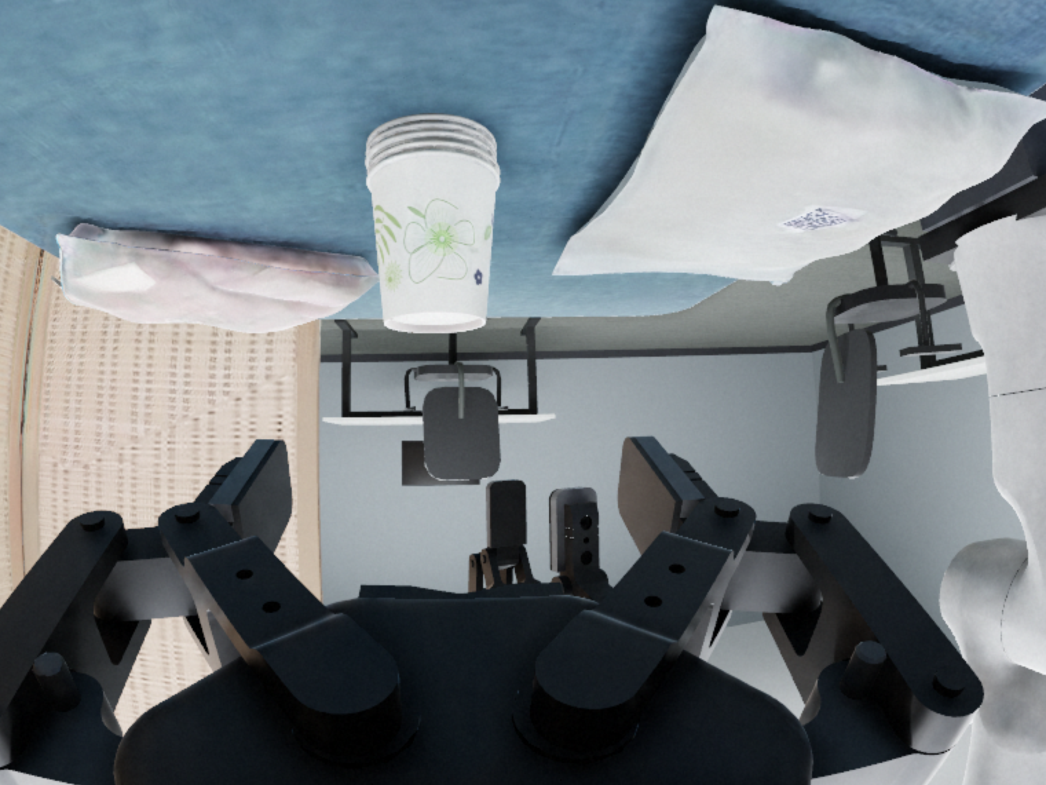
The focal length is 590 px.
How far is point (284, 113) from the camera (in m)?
0.278
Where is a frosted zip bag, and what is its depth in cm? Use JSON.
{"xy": [132, 291], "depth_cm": 42.7}
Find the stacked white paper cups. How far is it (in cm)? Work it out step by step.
Position in the image: (454, 234)
Endpoints: (376, 241), (491, 241)
Size in the image = 491 − 376 = 115 px
Actual size ≈ 5.9 cm
Distance from the camera = focal length × actual size / size in the image = 590 × 5.9 / 115 = 30.3 cm
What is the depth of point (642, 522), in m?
0.127
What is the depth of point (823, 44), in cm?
18.6
